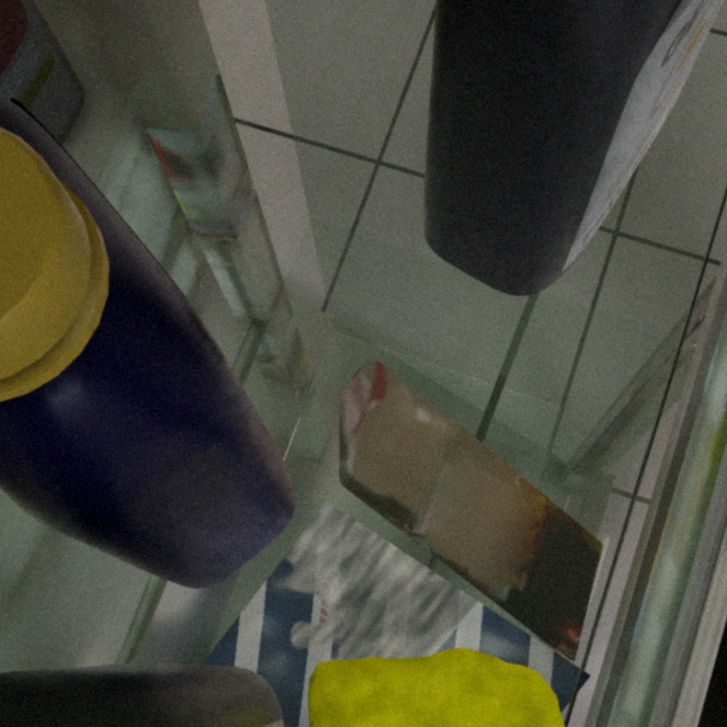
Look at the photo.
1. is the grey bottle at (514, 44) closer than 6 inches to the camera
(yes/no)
No.
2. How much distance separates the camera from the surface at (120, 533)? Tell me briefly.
Estimated at 9.7 inches.
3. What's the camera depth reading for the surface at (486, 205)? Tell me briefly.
Roughly 12.9 inches.
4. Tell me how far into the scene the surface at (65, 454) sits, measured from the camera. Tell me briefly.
Looks like 8.2 inches.
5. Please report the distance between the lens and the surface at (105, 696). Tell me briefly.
About 7.8 inches.
